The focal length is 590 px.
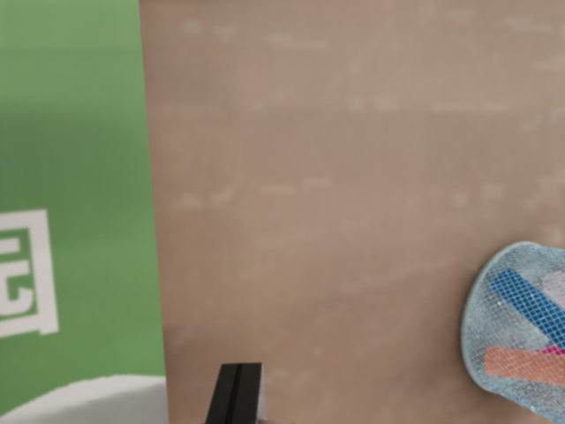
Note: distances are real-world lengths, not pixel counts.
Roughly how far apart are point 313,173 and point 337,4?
65 mm

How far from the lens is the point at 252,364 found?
155mm

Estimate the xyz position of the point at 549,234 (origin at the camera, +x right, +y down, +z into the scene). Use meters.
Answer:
(0.145, 0.012, 0.318)

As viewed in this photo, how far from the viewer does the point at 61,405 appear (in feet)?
0.45

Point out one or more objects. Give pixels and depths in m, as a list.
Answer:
- mesh pen cup (476, 327): 0.282 m

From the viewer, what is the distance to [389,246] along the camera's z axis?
0.26m

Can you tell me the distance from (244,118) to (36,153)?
0.10 m

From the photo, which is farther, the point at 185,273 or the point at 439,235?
the point at 439,235

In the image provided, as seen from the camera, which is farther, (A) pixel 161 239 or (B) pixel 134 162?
(A) pixel 161 239

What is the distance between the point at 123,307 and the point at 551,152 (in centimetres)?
25.2

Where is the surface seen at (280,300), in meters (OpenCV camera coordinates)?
(-0.001, 0.035, 0.230)

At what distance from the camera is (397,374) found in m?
0.27

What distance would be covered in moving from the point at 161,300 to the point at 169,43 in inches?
3.42

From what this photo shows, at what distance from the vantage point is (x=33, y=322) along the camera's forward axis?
0.13 meters

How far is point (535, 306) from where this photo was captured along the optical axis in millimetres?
274

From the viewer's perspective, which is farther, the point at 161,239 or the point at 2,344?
the point at 161,239

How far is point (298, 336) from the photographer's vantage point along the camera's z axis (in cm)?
23.7

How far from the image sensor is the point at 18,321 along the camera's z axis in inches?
5.13
